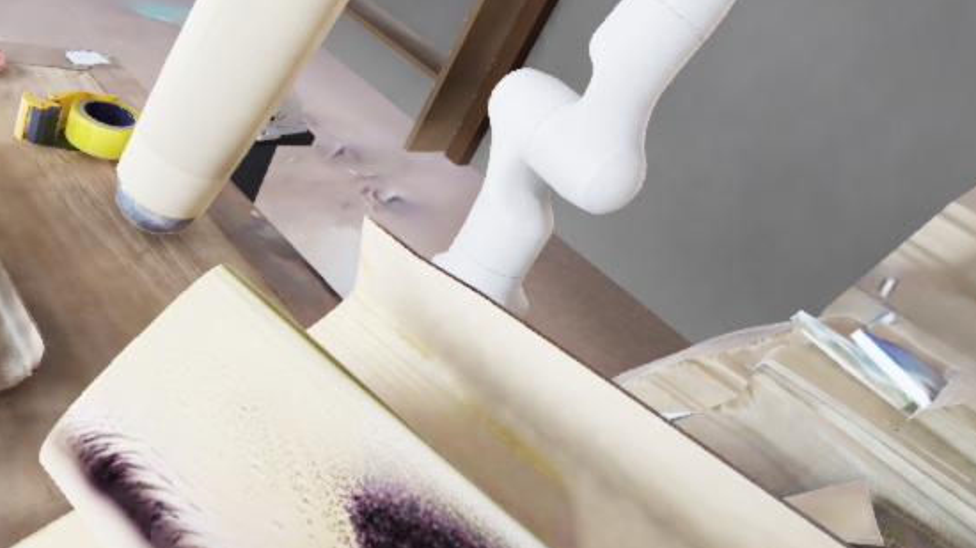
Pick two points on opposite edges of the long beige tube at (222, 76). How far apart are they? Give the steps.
Real span ≈ 13.8 cm
Edge pixels: (172, 51), (280, 105)
Span in the image = √((280 − 172)² + (105 − 51)²) = 121 px
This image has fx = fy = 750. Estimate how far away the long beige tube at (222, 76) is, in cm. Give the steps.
Depth = focal length × real span ÷ span in the image = 750 × 13.8 ÷ 121 = 85.5 cm
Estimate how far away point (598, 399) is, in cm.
36.7
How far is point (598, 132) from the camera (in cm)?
88.4
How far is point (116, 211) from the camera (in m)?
1.027
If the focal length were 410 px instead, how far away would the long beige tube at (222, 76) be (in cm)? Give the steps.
Depth = focal length × real span ÷ span in the image = 410 × 13.8 ÷ 121 = 46.8 cm
